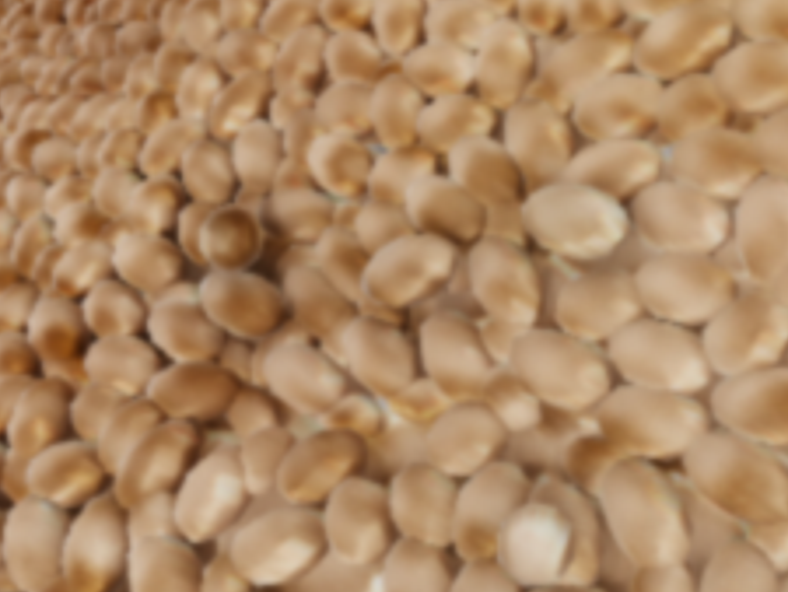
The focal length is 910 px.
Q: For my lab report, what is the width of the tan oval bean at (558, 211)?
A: 1.1 centimeters
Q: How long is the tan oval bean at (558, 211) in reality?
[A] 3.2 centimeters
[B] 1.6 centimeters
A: B
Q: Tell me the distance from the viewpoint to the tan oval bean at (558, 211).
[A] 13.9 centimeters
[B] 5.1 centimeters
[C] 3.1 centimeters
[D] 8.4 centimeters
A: A
